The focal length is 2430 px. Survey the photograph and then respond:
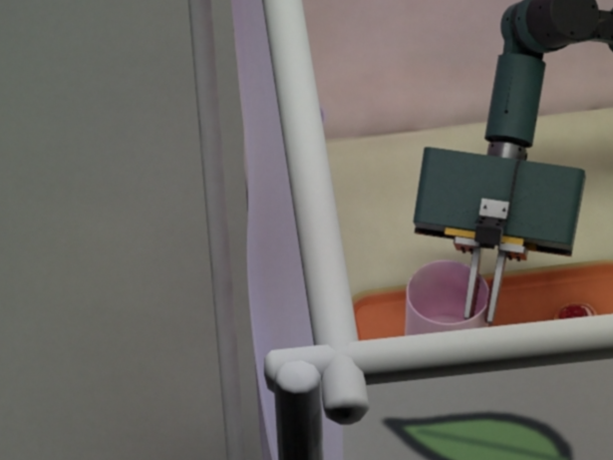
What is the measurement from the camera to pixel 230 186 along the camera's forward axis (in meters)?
3.559

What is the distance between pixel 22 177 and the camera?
358.2 centimetres

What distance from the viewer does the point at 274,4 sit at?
4.652ft

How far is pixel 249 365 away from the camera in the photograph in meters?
3.338

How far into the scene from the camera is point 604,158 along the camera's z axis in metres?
2.582

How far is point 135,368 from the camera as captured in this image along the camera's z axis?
3.340m

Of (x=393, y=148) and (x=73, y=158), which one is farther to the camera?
(x=73, y=158)

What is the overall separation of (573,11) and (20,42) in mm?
1661

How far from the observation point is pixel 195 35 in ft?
8.274

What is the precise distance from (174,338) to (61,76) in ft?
1.811

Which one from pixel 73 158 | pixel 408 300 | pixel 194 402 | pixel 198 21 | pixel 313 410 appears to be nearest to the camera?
pixel 313 410

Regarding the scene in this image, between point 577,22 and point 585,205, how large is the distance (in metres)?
0.324

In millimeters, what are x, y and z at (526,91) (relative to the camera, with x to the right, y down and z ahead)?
(209, -132, 2310)

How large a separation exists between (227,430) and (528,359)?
5.931 feet

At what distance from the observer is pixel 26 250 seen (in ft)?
11.438

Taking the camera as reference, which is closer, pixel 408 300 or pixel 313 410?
pixel 313 410

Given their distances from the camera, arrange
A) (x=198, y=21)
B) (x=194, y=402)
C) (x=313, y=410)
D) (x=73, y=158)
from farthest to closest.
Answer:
1. (x=73, y=158)
2. (x=194, y=402)
3. (x=198, y=21)
4. (x=313, y=410)

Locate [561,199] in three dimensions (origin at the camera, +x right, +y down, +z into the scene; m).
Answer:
(0.240, -0.029, 2.282)

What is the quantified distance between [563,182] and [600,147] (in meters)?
0.319

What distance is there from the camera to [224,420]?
3.025 meters

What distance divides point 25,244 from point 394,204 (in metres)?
1.070

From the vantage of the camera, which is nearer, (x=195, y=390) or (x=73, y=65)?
(x=195, y=390)

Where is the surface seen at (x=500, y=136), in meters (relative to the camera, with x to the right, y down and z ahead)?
(0.185, -0.089, 2.315)
